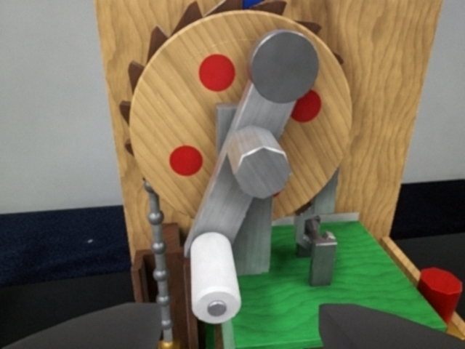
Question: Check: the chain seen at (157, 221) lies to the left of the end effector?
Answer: yep

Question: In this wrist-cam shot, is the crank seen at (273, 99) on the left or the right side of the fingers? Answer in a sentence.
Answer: I'm going with right.

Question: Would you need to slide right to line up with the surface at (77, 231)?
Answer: nope

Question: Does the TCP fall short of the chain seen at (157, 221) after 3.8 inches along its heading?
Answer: nope

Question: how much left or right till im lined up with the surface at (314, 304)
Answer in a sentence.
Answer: My estimate is 1.4 inches to the right.

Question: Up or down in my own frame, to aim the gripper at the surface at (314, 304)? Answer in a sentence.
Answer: For pointing at the surface at (314, 304), the required vertical shift in the gripper's frame is down.

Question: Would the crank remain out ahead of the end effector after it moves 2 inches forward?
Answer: nope

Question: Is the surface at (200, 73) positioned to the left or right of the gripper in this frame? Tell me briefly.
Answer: From what I can see, left.

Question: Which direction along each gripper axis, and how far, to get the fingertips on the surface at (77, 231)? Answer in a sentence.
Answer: The TCP reaches the surface at (77, 231) after a tool-frame translation of 8.5 inches to the left, 2.5 inches down and 15.3 inches forward.

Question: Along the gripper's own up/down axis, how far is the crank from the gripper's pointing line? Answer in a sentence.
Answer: You need 2.4 inches up.

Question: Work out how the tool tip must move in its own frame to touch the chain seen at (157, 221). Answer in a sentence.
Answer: Shift 1.4 inches to the left, 0.5 inches up and 2.4 inches forward.

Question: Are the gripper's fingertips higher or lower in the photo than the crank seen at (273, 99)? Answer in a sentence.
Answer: In the photo, the gripper's fingertips appear lower than the crank seen at (273, 99).

